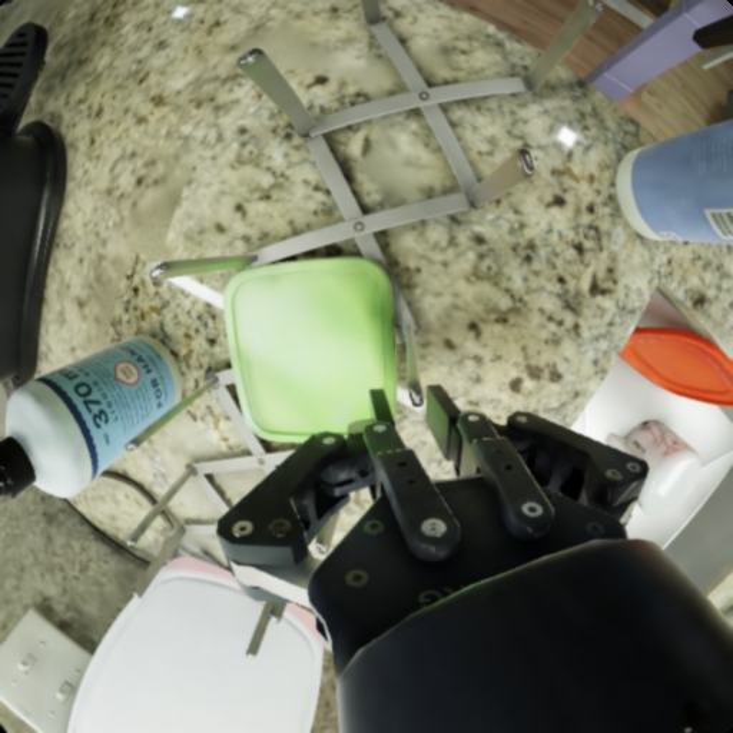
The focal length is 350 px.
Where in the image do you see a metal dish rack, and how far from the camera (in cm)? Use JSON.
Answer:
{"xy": [278, 86], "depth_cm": 10.8}

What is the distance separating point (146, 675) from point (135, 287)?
1.081ft

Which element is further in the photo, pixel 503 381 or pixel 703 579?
pixel 703 579

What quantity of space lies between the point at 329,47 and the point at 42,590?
1.789ft

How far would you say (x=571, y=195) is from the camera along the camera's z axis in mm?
171

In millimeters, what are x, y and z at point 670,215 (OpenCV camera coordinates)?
(157, -78, 123)

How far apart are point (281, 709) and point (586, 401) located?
14.52 inches

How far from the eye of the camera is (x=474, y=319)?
20.2 cm

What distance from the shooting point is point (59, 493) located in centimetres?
12.8

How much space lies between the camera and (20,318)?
21.6 centimetres

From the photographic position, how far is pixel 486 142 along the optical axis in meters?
0.17

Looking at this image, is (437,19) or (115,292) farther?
(115,292)

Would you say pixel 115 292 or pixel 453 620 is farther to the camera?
pixel 115 292

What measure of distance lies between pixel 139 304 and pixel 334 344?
152 millimetres

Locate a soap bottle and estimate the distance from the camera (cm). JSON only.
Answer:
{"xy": [79, 437], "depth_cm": 13.2}

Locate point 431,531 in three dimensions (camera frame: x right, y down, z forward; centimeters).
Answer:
(1.4, 3.6, 7.1)

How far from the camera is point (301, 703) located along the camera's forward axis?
219 mm

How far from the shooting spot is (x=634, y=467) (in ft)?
0.29

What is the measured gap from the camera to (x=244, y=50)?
0.514 feet
